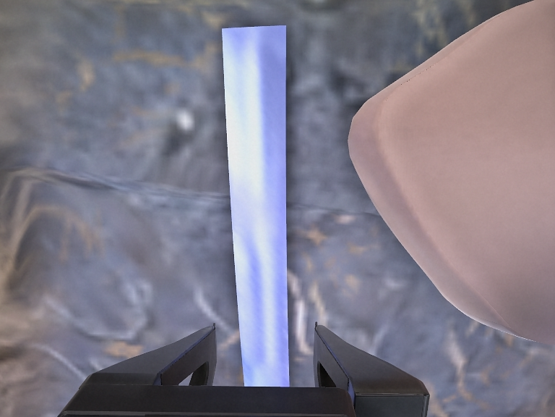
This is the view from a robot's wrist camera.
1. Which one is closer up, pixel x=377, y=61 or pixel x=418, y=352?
pixel x=377, y=61
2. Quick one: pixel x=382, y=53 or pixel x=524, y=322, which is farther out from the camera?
pixel x=382, y=53
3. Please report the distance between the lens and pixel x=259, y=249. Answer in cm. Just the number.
18.5
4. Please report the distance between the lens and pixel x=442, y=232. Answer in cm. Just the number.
12.3
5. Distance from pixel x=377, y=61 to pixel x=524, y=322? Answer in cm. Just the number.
11.7
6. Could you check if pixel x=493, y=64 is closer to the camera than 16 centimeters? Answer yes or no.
yes
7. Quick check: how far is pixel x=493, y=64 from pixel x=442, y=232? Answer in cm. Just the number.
5.5
